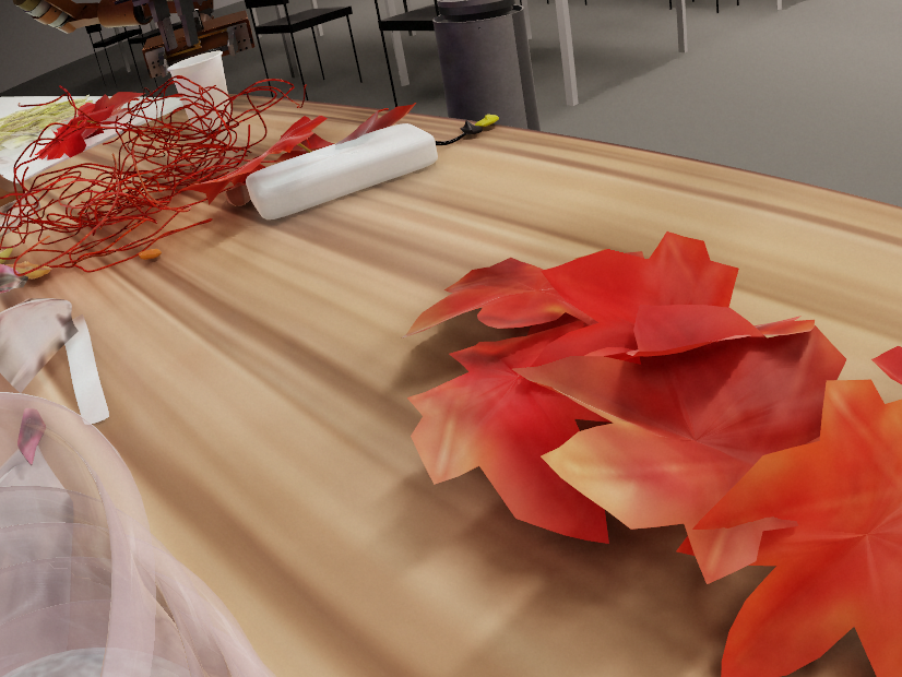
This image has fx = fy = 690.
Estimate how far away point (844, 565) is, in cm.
17.5
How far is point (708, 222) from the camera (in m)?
0.411
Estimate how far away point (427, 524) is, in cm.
25.2
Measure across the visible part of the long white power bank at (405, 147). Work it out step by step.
Physical size ~ 24.7 cm
Edge pixels: (234, 205), (498, 117)
Size in the image = sqrt((498 - 234)**2 + (205 - 117)**2) = 278 px
